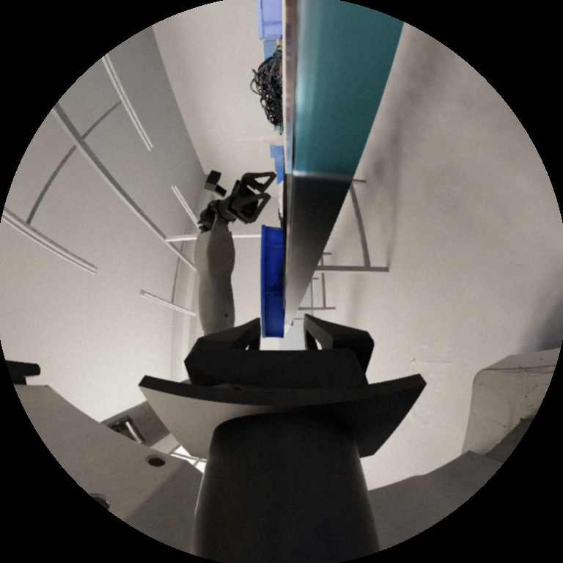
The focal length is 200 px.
**Question:** Estimate the real-world distance between the spot at pixel (293, 289) and the spot at pixel (498, 258). [inches] Roughly is fine. Number only.
**Answer:** 31

**Question:** Report the depth difference of the spot at pixel (396, 190) with respect to the spot at pixel (339, 422). [inches] Roughly is fine. Number only.
**Answer:** 43

**Question:** Tell me the depth offset from the spot at pixel (251, 355) to the spot at pixel (293, 289). [inches] Roughly is fine. Number only.
**Answer:** 8

